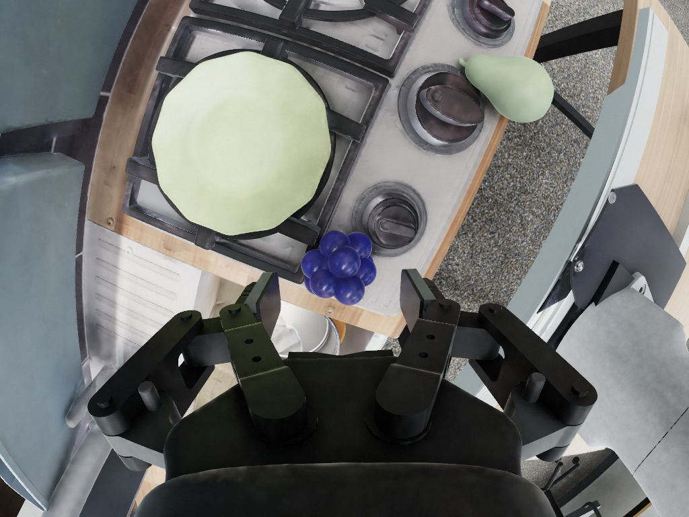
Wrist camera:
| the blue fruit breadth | 4.2 cm |
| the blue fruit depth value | 16.1 cm |
